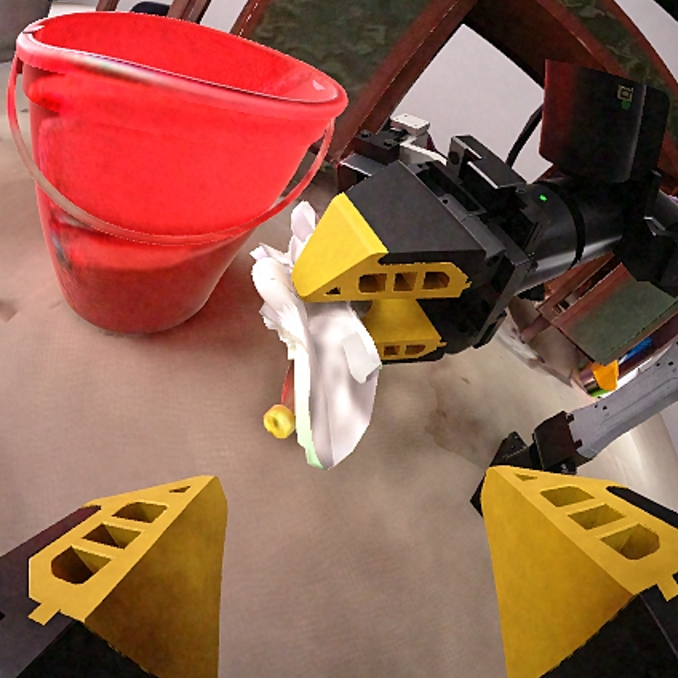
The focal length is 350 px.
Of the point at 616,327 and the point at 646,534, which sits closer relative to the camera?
the point at 646,534

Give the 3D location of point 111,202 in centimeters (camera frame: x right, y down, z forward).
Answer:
(-16.1, -9.7, 19.7)

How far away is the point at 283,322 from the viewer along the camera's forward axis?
0.13 meters

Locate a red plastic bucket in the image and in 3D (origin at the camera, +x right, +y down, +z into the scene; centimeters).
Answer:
(171, 151), at (-10.8, -12.0, 18.4)

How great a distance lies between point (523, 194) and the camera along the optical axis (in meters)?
0.12

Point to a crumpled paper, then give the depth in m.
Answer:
(327, 376), 0.128 m

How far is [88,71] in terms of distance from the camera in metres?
0.11

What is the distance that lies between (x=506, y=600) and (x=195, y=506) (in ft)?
0.26

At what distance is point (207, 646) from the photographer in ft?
0.18

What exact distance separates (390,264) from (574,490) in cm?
8.7

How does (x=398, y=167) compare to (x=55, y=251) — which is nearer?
(x=398, y=167)

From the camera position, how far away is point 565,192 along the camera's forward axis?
151 millimetres

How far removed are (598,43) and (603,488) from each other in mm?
624

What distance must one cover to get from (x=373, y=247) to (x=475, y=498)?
0.46m

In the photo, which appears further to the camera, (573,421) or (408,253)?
(573,421)

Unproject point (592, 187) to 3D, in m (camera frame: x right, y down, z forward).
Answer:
(0.147, -0.091, 0.153)

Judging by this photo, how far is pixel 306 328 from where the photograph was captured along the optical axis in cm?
12.6

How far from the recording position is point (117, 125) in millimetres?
149

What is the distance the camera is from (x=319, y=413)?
119mm
